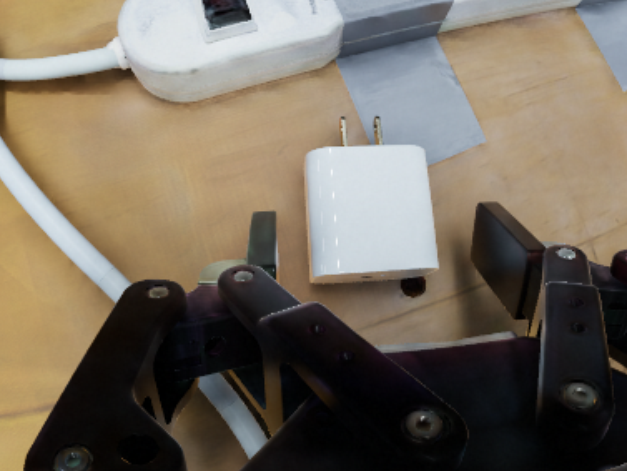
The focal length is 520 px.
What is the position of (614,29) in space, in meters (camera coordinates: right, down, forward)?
(0.156, -0.102, 0.218)

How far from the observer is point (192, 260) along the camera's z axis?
0.182m

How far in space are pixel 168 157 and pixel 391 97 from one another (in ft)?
0.299

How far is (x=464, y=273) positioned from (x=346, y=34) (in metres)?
0.101

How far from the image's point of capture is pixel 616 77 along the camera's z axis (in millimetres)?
211

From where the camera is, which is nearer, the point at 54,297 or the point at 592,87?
the point at 54,297

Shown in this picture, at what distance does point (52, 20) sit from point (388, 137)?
159 millimetres

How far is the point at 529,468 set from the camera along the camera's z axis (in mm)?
65

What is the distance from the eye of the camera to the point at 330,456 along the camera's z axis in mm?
71

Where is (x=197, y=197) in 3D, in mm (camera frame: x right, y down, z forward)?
(-43, -14, 187)

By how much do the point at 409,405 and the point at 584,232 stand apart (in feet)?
0.523

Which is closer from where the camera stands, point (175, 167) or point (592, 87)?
point (175, 167)

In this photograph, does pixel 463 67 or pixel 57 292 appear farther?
pixel 463 67

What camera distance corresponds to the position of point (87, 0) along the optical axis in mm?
202

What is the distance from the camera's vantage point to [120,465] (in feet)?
0.211

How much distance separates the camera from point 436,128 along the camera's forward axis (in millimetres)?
198

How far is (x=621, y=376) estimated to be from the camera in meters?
0.081

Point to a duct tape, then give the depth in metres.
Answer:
(413, 67), 0.203 metres

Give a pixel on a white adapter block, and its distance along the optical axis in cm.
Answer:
(350,197), 16.3 cm
